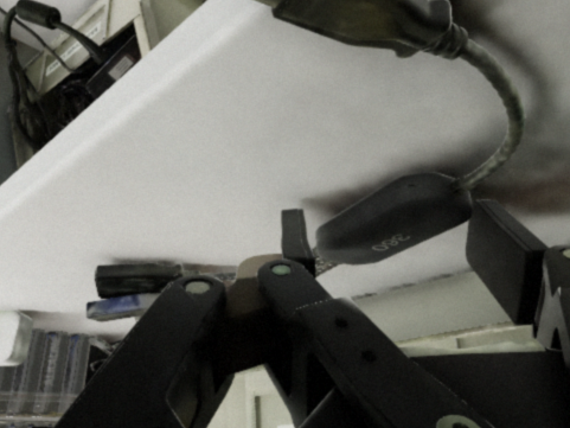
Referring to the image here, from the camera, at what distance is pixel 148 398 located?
7.9cm

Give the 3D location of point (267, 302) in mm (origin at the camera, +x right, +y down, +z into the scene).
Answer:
(-4, 20, 111)

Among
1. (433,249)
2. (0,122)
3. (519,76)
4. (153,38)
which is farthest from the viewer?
(0,122)

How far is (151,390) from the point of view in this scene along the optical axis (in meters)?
0.081

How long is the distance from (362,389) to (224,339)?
0.139ft

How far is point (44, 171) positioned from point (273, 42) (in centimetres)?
8.5

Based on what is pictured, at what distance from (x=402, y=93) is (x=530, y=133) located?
0.134 feet

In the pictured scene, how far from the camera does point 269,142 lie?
12.9cm

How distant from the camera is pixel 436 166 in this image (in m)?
0.142

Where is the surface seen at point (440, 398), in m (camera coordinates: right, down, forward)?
(0.022, 0.027, 0.072)

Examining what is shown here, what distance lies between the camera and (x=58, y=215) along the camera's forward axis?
16.4 cm

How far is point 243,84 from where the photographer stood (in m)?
0.108

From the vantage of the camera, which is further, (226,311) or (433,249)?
(433,249)

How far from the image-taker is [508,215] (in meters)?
0.144

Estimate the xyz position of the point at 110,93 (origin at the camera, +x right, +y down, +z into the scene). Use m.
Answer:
(-0.045, -0.031, 0.128)

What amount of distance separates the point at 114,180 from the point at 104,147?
0.018 meters

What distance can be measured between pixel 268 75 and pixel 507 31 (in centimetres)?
4.8

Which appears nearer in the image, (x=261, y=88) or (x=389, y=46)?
(x=389, y=46)

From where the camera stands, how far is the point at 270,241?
0.190 m

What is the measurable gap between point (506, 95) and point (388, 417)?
0.069m

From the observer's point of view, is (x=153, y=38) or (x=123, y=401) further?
(x=153, y=38)

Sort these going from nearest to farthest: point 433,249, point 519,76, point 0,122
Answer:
point 519,76 → point 433,249 → point 0,122

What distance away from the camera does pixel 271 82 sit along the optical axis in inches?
4.23
